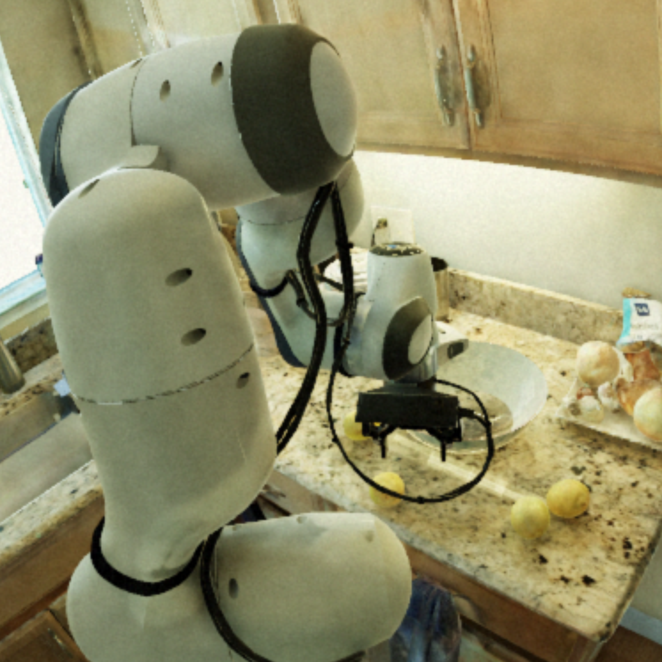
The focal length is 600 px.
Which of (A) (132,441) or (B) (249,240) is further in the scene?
(B) (249,240)

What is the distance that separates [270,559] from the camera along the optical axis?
364 millimetres

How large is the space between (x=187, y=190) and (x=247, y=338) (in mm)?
84

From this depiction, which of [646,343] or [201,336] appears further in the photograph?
[646,343]

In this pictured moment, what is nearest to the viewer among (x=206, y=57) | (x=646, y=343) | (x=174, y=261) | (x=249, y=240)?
(x=174, y=261)

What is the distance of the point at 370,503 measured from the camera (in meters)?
0.971

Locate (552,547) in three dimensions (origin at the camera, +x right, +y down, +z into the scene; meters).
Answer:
(0.349, 0.321, 0.833)

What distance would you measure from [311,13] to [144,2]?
1.569 feet

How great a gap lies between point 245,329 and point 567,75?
0.653m

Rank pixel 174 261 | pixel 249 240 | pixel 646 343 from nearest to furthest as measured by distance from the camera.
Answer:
1. pixel 174 261
2. pixel 249 240
3. pixel 646 343

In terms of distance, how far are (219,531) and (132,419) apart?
0.121 metres

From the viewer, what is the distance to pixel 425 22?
0.812 m

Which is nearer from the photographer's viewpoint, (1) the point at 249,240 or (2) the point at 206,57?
(2) the point at 206,57

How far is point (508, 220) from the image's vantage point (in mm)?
1271

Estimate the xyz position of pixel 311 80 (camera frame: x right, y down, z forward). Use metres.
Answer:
(-0.007, -0.129, 0.291)

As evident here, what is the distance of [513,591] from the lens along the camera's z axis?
784 mm

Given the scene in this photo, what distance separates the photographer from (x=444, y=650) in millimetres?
940

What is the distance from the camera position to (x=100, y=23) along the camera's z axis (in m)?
1.315

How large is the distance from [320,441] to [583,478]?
492 millimetres

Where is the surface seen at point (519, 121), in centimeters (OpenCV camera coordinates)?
(27.9, -30.2, 80.7)

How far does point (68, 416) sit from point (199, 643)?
1320 millimetres

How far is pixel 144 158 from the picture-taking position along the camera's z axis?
0.989 feet

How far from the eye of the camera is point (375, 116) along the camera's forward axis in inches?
38.15
